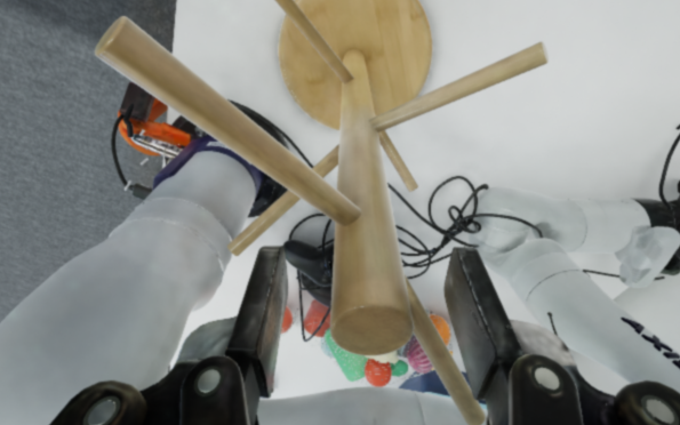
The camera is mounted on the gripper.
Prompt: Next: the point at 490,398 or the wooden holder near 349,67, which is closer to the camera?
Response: The point at 490,398

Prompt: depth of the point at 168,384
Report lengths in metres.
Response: Roughly 0.074 metres

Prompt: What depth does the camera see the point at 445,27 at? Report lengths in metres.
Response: Roughly 0.355 metres

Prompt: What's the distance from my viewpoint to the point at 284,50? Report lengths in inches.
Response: Roughly 14.1 inches

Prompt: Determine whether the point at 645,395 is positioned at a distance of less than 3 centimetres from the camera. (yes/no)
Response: No

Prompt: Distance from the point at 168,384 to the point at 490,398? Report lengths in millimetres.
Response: Roughly 74 millimetres

